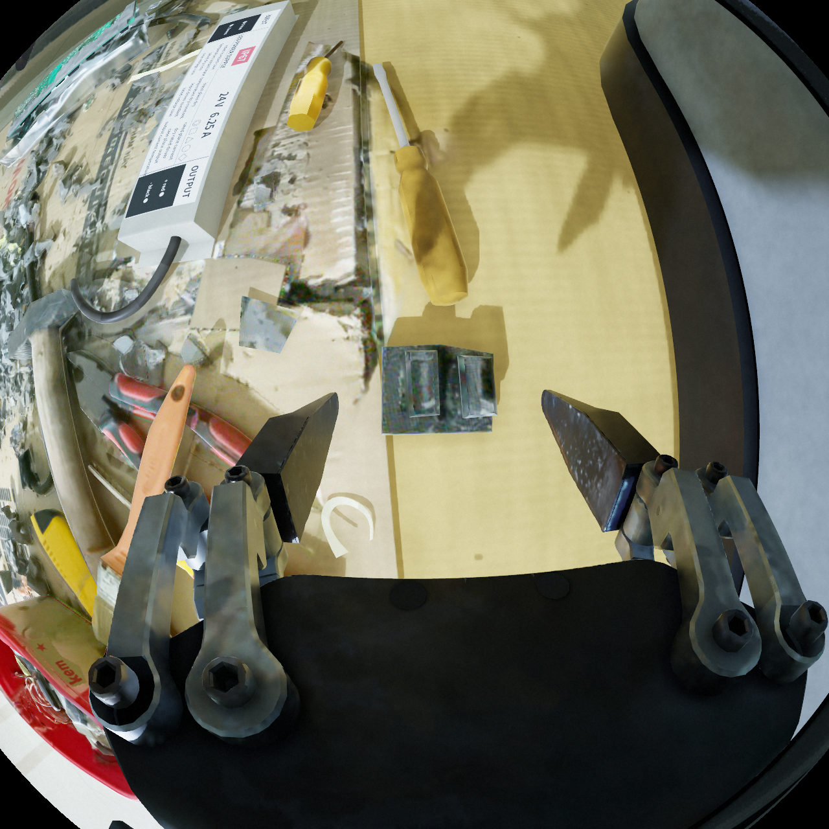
How far are the tips of the gripper jaws from the wooden handled hammer? Report lengths in mm. Number only.

243

How far past the fingertips, in the pointing direction, is the led power supply at pixel (x=193, y=133)? Report lengths in mm. Number only.

89

Shift the hand to face the led power supply at pixel (x=193, y=133): how much over and up or down? Report lengths in mm. Number only. Positive means right and down.

[-146, -141]

In the photo, does the spot at pixel (x=144, y=372) appear to the left of the hand?

Yes

Moving forward 70 millimetres along where it's aimed, does the hand stay short of the spot at pixel (x=655, y=168)?

No

